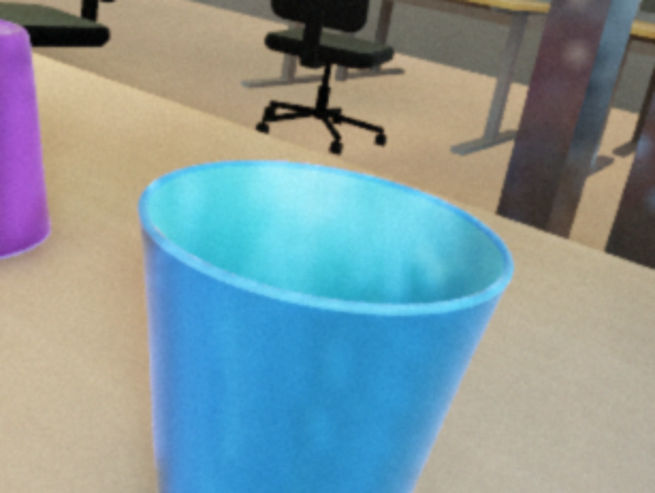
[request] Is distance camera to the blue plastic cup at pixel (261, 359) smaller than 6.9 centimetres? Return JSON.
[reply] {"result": false}
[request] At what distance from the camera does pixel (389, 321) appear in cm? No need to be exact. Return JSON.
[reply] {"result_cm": 13}
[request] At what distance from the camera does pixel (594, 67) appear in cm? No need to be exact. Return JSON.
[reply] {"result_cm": 59}
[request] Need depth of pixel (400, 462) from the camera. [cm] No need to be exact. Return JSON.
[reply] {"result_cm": 15}
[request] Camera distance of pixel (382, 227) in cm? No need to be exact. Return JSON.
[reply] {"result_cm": 19}
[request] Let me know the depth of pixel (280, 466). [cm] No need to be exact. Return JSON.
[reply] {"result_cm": 14}
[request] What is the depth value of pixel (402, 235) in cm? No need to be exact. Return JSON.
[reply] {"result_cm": 19}
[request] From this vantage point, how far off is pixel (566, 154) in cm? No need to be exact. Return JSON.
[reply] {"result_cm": 61}
